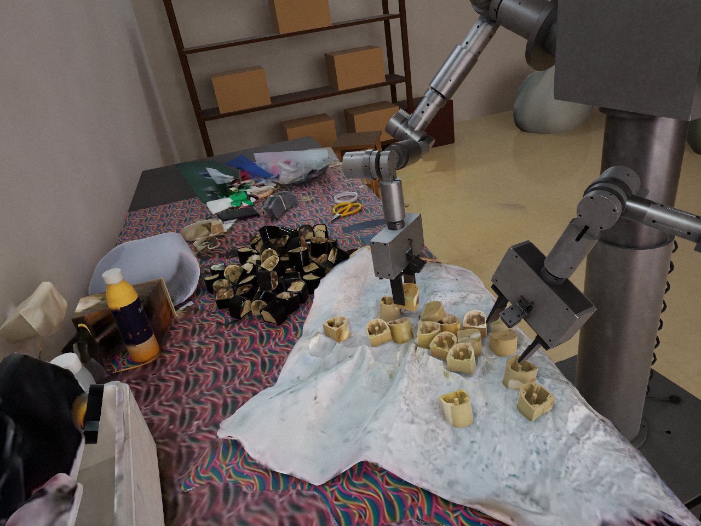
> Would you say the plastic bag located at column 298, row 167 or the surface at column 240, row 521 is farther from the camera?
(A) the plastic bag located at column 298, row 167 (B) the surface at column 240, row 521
A
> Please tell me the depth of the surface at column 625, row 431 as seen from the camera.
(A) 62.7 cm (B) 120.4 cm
B
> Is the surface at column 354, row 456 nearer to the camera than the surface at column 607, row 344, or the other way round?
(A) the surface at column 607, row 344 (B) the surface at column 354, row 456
B
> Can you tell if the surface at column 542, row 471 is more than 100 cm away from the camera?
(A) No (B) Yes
A
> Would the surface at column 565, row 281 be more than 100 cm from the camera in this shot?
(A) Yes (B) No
B
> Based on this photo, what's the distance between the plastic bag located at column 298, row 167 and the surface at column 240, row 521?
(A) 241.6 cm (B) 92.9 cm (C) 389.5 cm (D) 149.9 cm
D
